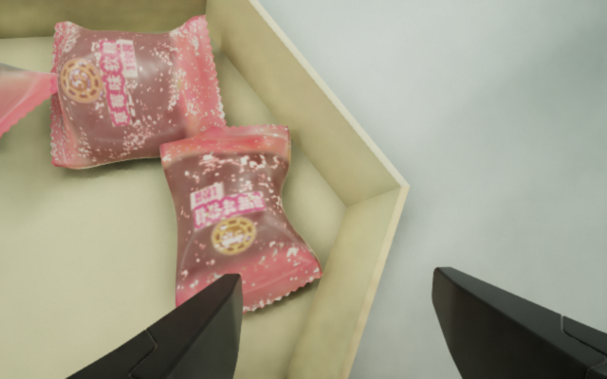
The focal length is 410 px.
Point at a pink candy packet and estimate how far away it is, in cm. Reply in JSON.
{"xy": [229, 216], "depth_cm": 13.5}
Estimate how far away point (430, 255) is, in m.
0.179
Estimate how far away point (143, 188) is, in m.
0.163
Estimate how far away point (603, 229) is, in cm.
19.3
